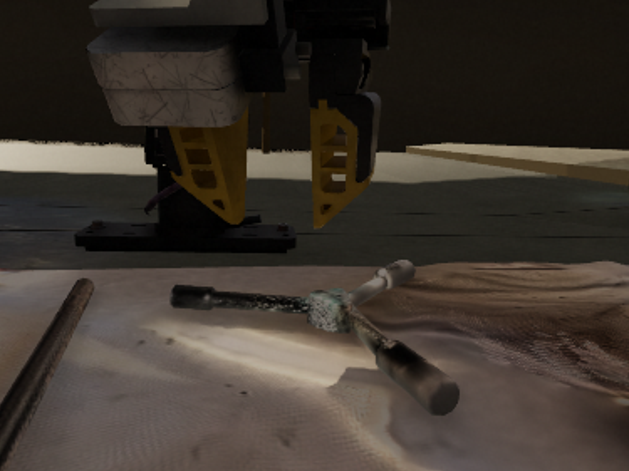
(1) how far between the surface at (252,351) and the surface at (171,439)
Solution: Around 8 cm, point to point.
(2) how far between the surface at (462,465) and the surface at (326,181)
Solution: Around 13 cm, point to point.
(3) how far between the surface at (0,445) and the surface at (183,176)
Solution: Around 13 cm, point to point.
(4) How far from the camera would you say the surface at (171,439) is?
Solution: Maybe 17 cm.
(5) Is the surface at (183,176) in excess of 50 cm from the lens?
Solution: No.
(6) What's the range from the camera to the surface at (326,181)?
Solution: That's 23 cm.
(7) what is distance of the surface at (252,351) to the camera
Solution: Roughly 25 cm from the viewpoint.
(8) How far off is the surface at (0,445) from whoever took this picture?
Solution: The depth is 15 cm.
